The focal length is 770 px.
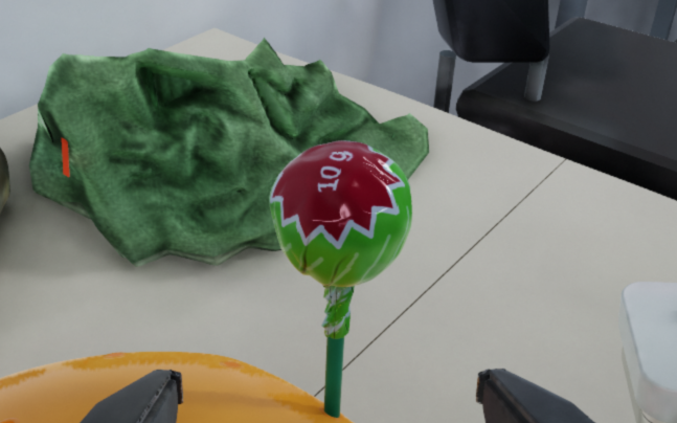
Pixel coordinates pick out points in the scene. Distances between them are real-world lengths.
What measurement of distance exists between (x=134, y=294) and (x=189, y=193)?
0.251 ft

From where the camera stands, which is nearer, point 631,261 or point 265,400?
point 265,400

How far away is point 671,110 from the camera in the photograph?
3.369 feet

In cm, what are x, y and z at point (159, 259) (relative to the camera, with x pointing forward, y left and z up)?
(53.3, 12.5, -3.3)

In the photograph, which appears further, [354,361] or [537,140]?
[537,140]

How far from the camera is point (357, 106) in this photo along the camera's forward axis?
2.248 ft

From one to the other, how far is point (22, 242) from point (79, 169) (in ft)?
0.27

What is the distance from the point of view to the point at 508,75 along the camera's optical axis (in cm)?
109.4

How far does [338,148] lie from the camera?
0.14 meters

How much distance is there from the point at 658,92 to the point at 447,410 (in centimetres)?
78.3

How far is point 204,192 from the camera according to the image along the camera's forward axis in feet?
1.70

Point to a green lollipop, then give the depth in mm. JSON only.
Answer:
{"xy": [361, 214], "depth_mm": 135}

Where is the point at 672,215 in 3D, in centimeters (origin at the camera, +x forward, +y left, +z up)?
(60.2, -25.5, -0.1)

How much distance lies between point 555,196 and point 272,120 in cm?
24.2

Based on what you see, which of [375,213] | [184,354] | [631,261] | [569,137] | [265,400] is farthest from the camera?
[569,137]

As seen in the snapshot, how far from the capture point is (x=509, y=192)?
618 mm

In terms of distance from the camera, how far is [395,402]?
1.456 feet

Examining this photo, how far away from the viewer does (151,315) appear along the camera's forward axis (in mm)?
489

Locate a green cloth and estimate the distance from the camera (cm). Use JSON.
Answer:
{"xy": [102, 107], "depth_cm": 53.8}
